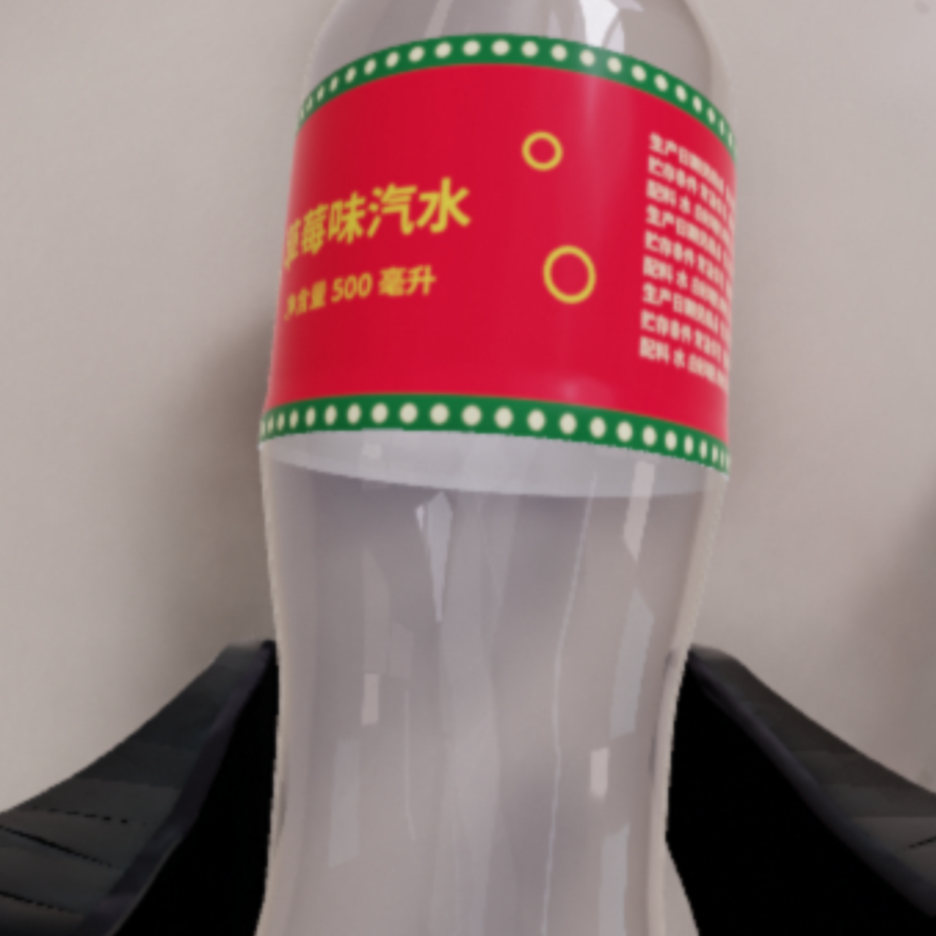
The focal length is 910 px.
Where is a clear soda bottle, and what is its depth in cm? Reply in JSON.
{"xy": [426, 603], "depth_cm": 8.6}
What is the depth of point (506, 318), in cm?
8.6
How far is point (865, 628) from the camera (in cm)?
14.1
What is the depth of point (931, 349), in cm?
14.5
